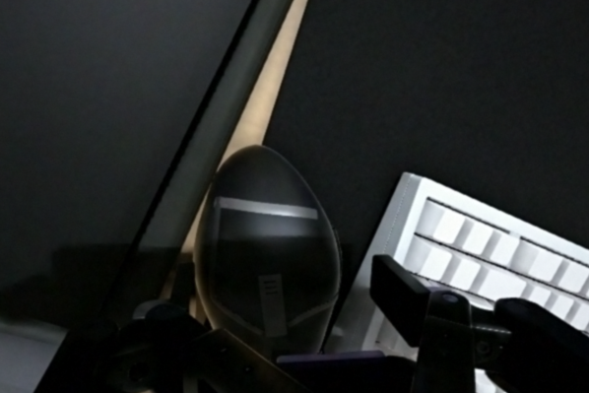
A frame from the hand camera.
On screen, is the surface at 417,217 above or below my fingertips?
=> above
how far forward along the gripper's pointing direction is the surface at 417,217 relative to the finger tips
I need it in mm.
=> 6 millimetres
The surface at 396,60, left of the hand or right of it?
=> right
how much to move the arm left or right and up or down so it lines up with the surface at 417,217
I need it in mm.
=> right 69 millimetres / up 21 millimetres
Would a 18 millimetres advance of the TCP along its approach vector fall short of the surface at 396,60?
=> yes
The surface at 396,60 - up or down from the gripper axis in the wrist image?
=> up
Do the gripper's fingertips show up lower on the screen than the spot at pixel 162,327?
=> no
